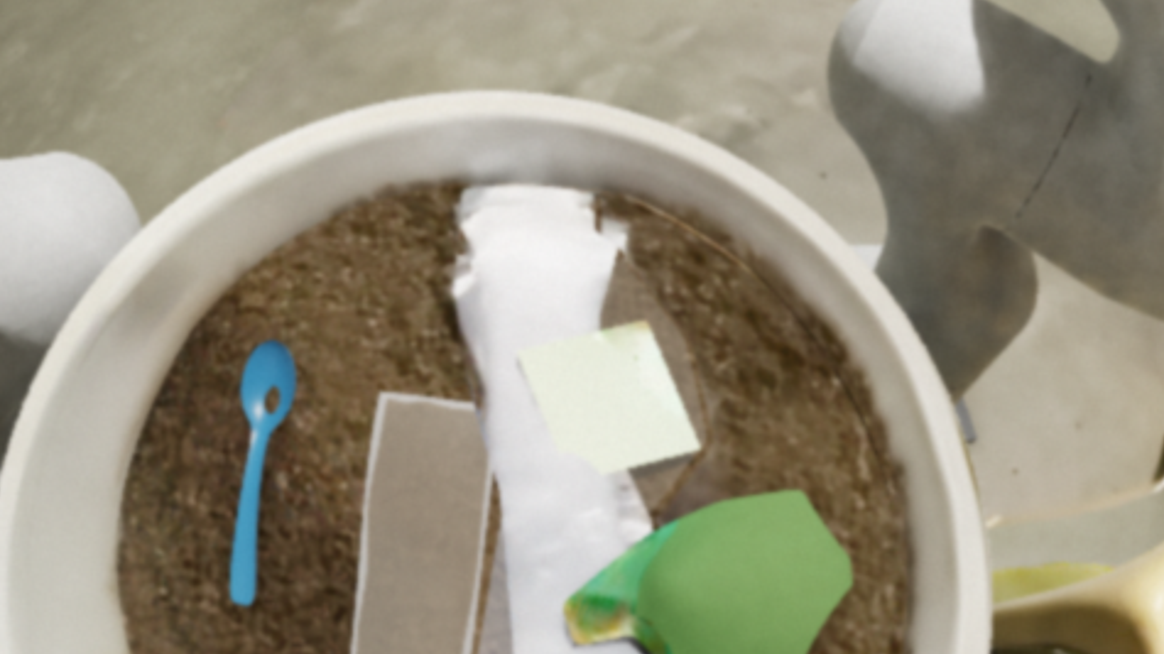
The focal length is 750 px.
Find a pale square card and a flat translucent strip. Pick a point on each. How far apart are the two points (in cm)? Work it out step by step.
Pale square card: pixel (599, 378), depth ≈ 23.8 cm
Flat translucent strip: pixel (422, 442), depth ≈ 23.8 cm
Difference across the image ≈ 6.1 cm
Depth difference = 23.8 − 23.8 = 0.0 cm
Straight-line distance = √(difference across the image² + depth difference²) = √(6.1² + 0.0²) = 6.1 cm
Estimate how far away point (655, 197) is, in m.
0.256
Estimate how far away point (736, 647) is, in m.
0.205
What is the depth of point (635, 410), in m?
0.236
